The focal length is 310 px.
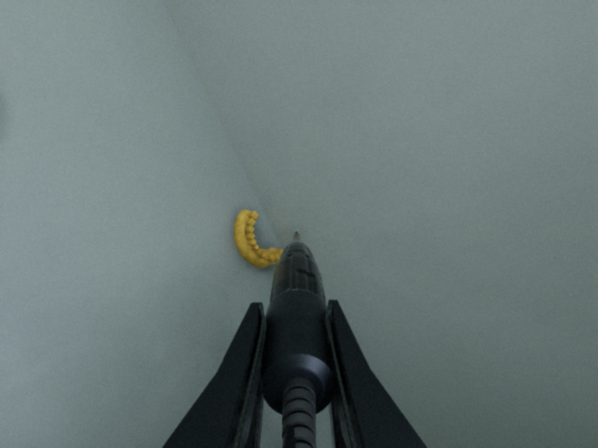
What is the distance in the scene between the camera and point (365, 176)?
0.244 metres

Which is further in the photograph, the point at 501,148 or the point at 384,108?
the point at 384,108

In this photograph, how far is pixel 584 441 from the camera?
9.37 inches

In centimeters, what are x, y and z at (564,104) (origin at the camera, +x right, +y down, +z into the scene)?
(14.0, -6.3, 16.4)

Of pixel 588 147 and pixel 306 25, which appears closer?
pixel 588 147

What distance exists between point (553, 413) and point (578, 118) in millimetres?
223

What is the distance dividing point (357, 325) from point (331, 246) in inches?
3.58

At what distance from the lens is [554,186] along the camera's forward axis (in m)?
0.181

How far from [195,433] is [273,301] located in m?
0.060

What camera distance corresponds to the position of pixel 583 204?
178 mm

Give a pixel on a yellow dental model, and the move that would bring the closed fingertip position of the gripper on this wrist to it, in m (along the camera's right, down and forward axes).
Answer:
[245,235], offset (-0.048, -0.025, 0.162)

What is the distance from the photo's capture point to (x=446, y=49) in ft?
0.597

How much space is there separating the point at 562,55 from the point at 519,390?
24.2 cm

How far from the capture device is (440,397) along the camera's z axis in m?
0.298

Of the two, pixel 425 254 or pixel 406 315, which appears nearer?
pixel 425 254

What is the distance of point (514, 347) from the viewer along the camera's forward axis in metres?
0.237

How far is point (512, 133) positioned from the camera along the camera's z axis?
0.596 ft

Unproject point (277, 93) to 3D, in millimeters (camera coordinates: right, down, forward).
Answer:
(-17, -107, 255)

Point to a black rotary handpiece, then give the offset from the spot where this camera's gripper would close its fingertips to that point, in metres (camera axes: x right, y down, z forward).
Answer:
(297, 338), offset (0.000, -0.001, -0.026)
